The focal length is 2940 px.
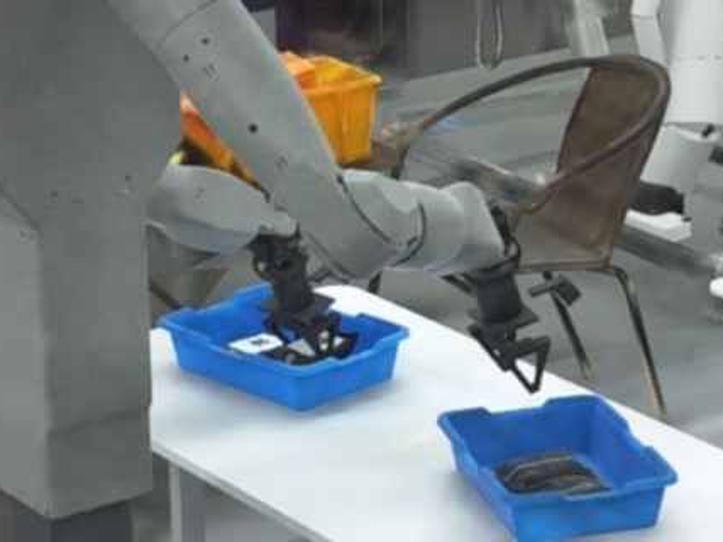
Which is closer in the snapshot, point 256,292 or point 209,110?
point 209,110

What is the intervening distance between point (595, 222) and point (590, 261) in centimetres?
17.9

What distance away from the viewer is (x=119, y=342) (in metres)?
3.689

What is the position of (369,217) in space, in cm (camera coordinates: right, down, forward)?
(0.9, -6.0, 328.3)

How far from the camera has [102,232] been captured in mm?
3632

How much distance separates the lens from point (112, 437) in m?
3.733

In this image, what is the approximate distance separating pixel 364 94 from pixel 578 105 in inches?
35.44

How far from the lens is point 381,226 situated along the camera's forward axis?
129.49 inches

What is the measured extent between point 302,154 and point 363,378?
102.9 centimetres

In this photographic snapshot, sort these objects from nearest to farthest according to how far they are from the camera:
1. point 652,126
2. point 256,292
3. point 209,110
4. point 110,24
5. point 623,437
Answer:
1. point 209,110
2. point 110,24
3. point 623,437
4. point 256,292
5. point 652,126

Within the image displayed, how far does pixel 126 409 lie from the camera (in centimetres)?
372.2

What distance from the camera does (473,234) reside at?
358.1 centimetres

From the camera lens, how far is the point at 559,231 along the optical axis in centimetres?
612.3

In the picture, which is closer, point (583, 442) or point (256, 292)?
point (583, 442)

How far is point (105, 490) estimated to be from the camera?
3.747 meters

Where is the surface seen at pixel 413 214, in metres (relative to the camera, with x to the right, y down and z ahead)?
(0.060, -0.065, 3.360)

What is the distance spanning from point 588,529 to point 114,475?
2.003 ft
